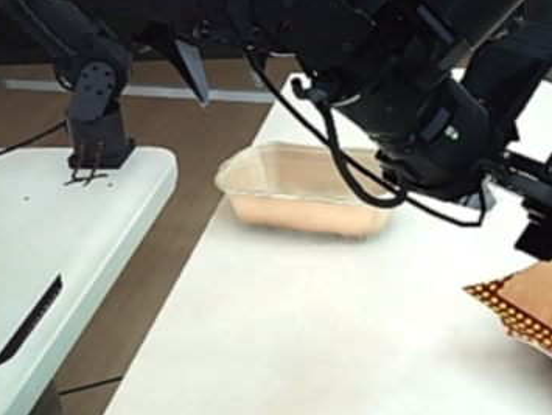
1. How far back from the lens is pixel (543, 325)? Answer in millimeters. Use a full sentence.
The depth at pixel (543, 325) is 650 mm.
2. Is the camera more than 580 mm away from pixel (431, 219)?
Yes
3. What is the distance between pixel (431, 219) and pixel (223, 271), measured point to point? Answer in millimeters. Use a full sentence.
The real-world distance between pixel (431, 219) and pixel (223, 271) is approximately 207 mm.
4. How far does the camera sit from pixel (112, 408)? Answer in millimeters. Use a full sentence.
Pixel (112, 408) has a depth from the camera of 717 mm.
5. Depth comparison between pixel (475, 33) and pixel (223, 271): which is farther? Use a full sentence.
Between pixel (475, 33) and pixel (223, 271), the more distant from the lens is pixel (223, 271).
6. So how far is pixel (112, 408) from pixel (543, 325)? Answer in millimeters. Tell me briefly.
Straight-line distance, pixel (112, 408) to pixel (543, 325): 326 mm.
